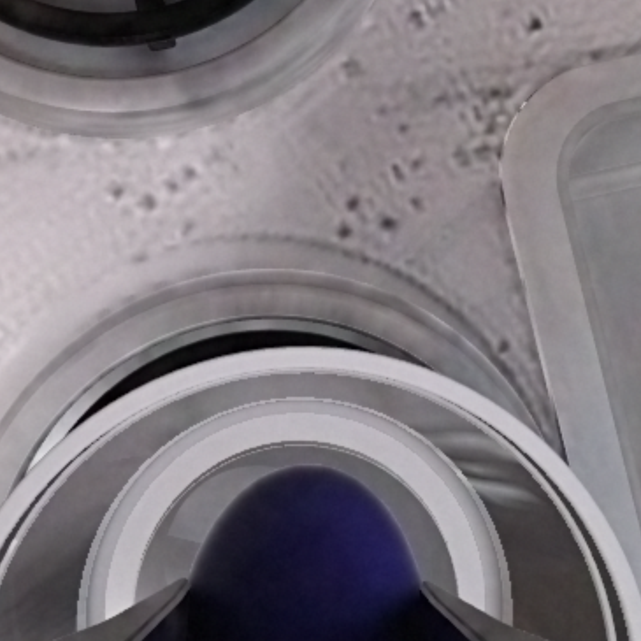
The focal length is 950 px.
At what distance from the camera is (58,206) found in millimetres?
214

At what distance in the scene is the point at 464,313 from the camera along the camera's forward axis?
0.716ft

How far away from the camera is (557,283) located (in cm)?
21.6

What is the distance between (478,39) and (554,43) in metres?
0.02

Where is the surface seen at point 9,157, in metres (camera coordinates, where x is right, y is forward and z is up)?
(-0.070, 0.214, 0.037)

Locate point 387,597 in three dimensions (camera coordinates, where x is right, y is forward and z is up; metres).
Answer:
(0.010, 0.144, -0.041)

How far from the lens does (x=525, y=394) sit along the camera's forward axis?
21.9 centimetres

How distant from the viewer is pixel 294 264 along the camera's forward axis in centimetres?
21.7

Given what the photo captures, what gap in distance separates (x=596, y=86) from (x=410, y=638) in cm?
13.4

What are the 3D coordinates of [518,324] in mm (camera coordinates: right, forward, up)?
(46, 219, -1)

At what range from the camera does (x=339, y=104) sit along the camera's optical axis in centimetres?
21.7

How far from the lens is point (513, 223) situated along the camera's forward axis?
0.22 m

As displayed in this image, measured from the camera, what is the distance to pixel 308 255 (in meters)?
0.22

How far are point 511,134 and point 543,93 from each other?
0.48 inches

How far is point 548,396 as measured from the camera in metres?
0.22

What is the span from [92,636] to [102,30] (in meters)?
0.13
